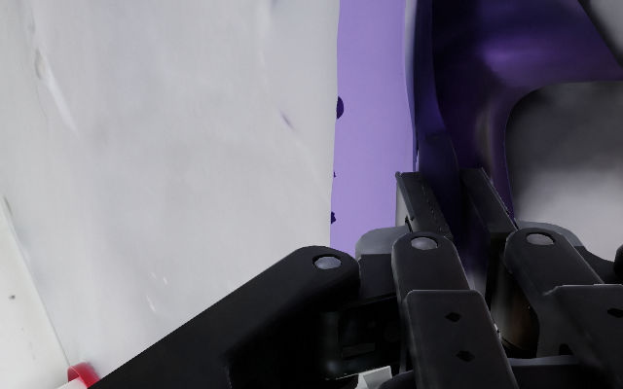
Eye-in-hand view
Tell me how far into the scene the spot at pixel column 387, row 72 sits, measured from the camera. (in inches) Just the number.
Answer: 8
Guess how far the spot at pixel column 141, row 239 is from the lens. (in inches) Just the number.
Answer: 20
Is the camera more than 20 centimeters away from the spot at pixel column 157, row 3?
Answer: yes
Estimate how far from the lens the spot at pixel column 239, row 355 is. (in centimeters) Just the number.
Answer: 10
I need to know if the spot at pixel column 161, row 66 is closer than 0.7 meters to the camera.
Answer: yes
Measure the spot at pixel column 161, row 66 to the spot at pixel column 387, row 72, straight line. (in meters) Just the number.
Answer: 0.21
